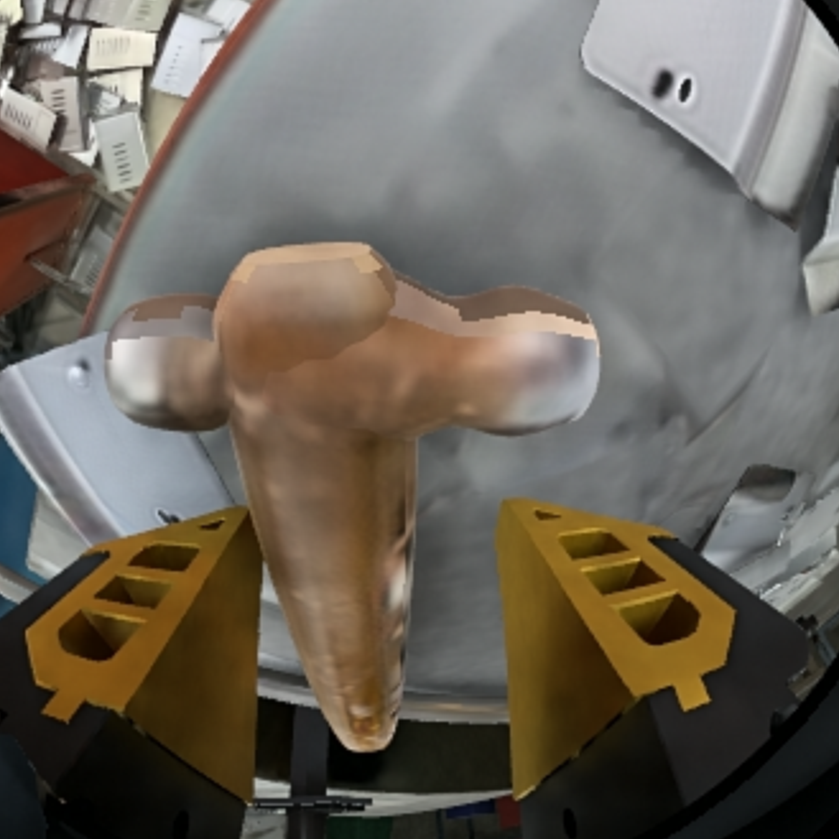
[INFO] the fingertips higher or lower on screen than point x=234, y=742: Higher
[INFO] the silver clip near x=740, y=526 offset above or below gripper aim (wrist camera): Down: 3 centimetres
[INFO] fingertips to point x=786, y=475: 15 centimetres
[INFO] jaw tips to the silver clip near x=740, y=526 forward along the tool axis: 1 centimetre
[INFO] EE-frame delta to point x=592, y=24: Right: 4 centimetres, up: 10 centimetres, forward: 1 centimetre
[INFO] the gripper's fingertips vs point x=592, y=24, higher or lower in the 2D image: Lower
